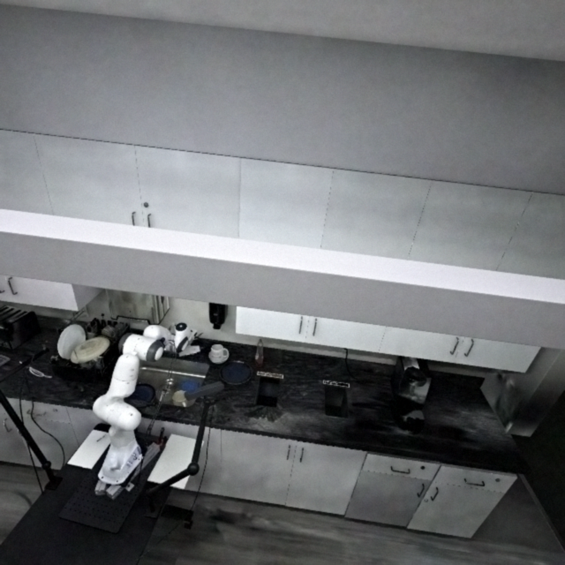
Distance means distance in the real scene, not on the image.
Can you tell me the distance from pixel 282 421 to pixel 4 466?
7.084ft

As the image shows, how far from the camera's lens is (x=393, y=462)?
6.188ft

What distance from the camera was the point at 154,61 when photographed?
4.268ft

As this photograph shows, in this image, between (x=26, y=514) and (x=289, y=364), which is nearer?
(x=26, y=514)

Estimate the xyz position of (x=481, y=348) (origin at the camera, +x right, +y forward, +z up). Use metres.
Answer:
(1.108, 1.803, -0.366)

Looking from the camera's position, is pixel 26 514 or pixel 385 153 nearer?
pixel 385 153

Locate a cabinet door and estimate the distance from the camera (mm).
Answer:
(320,466), 1992 mm

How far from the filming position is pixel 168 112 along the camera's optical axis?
1.386 m

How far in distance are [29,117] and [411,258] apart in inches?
73.92

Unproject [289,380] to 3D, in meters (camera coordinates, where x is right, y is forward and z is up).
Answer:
(0.046, 2.247, -0.677)

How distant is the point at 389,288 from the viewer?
2.104ft

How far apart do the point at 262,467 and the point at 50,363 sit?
1449 millimetres

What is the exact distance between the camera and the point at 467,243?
1.527 meters

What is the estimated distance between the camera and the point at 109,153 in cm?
148.8

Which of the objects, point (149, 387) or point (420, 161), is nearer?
point (420, 161)

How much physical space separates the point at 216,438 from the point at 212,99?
5.960 ft

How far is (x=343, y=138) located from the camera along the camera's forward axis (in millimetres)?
1369

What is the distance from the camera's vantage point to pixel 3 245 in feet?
2.229
